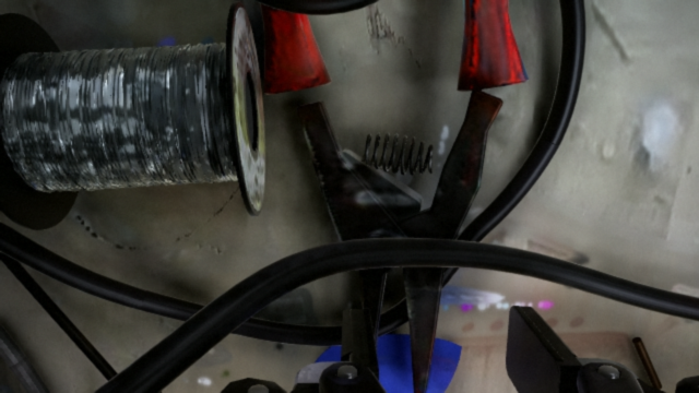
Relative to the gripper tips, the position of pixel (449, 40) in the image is higher.
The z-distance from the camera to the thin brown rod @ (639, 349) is 7 inches.
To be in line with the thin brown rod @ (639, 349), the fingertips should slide 3 inches to the right.
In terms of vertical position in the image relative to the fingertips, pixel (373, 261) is further up.
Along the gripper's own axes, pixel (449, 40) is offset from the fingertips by 0 inches to the right, 3 inches up and 1 inch forward.
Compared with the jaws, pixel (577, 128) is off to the right.
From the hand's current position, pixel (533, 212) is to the right.
